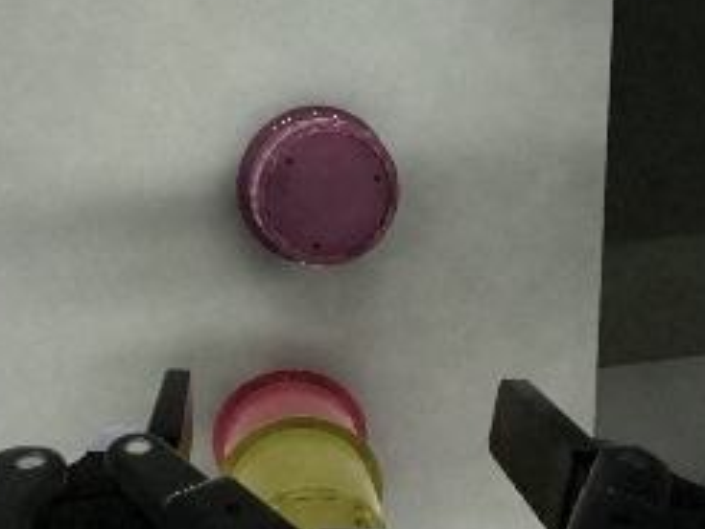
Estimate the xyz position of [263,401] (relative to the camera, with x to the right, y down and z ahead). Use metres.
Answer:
(-0.038, 0.057, 0.253)

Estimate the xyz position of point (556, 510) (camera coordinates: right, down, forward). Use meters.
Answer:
(0.041, 0.052, 0.136)

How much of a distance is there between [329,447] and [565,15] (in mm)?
182

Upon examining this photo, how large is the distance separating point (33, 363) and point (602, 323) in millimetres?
903

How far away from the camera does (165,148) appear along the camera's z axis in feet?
0.78

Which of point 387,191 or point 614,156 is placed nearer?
point 387,191

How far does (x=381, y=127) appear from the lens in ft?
0.84

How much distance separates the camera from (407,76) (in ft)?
0.83

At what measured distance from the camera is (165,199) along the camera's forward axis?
0.24 metres

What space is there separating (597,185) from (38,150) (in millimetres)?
222

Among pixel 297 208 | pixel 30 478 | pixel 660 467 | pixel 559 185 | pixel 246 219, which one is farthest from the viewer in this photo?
pixel 559 185

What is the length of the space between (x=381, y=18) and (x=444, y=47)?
0.087 ft

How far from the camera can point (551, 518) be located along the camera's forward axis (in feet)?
0.45

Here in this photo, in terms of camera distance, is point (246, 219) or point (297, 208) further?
point (246, 219)

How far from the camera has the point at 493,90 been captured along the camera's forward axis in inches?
10.27

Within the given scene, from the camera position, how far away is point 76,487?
101 mm

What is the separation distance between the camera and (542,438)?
14.4 centimetres

